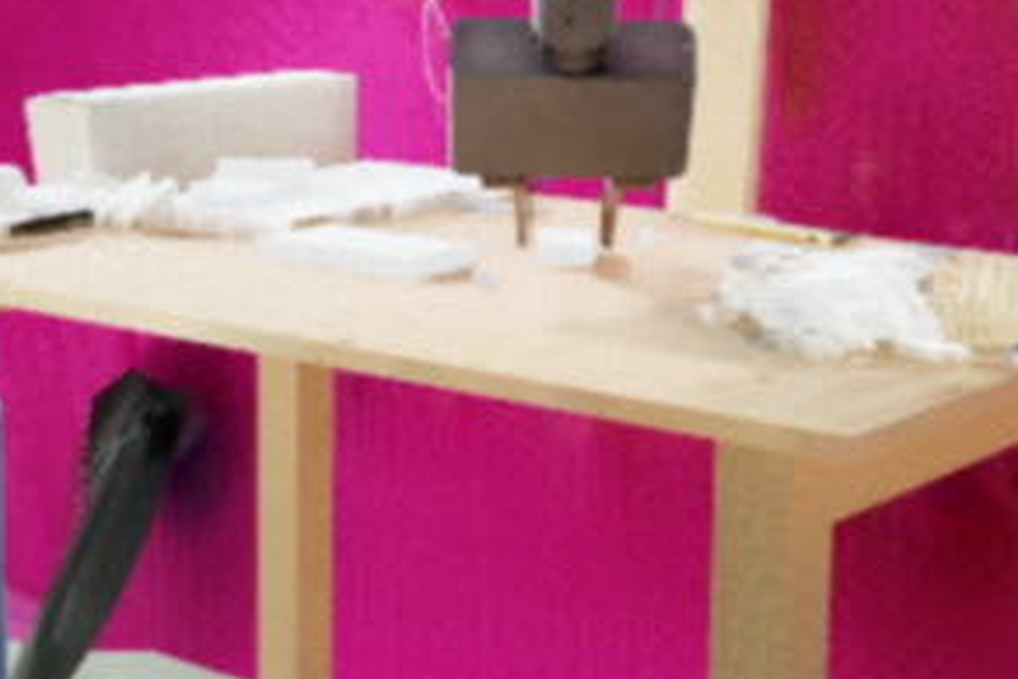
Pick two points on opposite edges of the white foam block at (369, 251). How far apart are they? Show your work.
True span ≈ 12.8 cm
Edges: (262, 236), (469, 265)
Span in pixels = √((469 − 262)² + (265 − 236)²) = 209 px
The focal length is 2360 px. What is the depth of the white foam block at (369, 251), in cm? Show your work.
Depth = focal length × true span / span in pixels = 2360 × 12.8 / 209 = 144.5 cm
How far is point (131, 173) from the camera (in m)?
1.610
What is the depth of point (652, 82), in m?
1.297
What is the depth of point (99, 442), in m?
2.123
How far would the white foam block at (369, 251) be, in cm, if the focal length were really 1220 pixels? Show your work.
Depth = focal length × true span / span in pixels = 1220 × 12.8 / 209 = 74.7 cm
